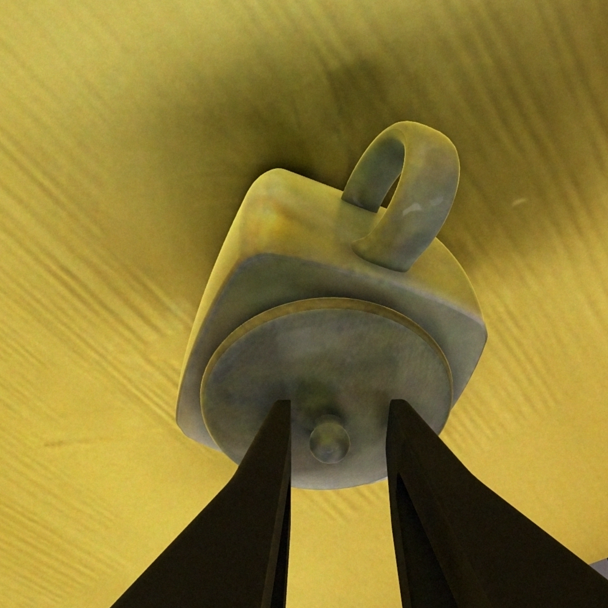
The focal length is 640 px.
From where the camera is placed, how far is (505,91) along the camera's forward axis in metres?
0.171

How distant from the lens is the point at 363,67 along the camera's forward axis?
167 mm

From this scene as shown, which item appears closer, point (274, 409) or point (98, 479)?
point (274, 409)

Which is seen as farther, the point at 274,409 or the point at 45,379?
the point at 45,379

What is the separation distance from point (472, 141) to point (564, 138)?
0.083 feet

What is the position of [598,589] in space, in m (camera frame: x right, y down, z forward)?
(0.033, 0.032, 0.071)

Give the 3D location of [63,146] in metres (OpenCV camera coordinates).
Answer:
(-0.066, -0.043, 0.176)

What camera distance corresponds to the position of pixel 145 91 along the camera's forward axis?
16.9cm

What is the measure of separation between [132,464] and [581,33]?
0.206 metres

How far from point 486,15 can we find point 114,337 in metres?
0.145

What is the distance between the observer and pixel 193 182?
0.183 m

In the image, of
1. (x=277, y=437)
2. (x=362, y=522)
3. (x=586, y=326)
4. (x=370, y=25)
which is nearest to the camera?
(x=277, y=437)

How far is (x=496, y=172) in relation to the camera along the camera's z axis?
0.183 metres

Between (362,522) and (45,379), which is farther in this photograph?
(362,522)

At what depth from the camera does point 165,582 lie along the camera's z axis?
7.2 centimetres

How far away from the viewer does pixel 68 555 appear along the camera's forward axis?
28.0cm

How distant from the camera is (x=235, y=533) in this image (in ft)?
0.268

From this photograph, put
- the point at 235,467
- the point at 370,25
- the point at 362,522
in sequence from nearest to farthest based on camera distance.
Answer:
the point at 370,25 < the point at 235,467 < the point at 362,522

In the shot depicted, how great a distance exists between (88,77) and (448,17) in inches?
3.62

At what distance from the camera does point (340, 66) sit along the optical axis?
0.545 feet

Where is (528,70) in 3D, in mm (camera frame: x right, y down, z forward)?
(58, -60, 168)

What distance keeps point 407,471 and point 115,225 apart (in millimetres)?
120

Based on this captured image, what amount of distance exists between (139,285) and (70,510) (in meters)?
0.118
